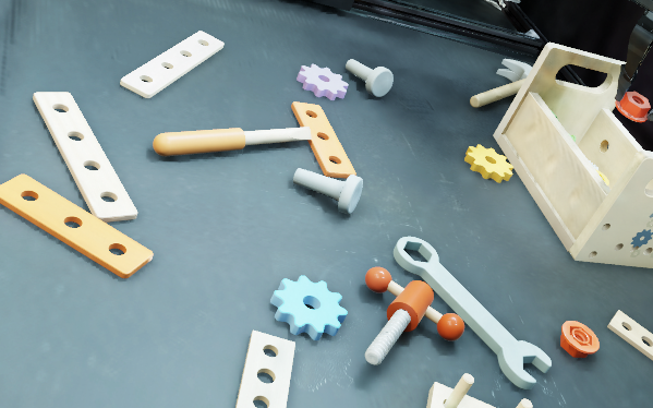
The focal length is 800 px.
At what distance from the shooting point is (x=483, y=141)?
0.89 metres

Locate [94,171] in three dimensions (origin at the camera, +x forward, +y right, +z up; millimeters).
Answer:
(610, -170, 24)

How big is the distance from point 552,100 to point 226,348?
514mm

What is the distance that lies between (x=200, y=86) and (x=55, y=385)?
36.8 cm

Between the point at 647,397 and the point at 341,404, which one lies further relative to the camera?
the point at 647,397

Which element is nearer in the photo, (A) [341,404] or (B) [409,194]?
(A) [341,404]

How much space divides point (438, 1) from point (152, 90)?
2.018 ft

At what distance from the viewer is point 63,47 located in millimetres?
737

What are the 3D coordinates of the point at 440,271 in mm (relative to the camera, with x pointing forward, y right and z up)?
(653, 94, -55)

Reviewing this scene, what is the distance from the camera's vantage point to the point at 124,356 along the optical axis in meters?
0.50

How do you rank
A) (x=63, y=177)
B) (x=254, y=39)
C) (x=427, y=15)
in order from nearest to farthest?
(x=63, y=177) < (x=254, y=39) < (x=427, y=15)

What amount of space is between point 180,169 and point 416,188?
0.23m

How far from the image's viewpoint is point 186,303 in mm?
546

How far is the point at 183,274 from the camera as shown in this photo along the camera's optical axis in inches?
22.31

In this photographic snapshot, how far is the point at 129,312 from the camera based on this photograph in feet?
1.72

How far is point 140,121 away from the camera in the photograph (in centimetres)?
68.9

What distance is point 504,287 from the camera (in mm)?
684
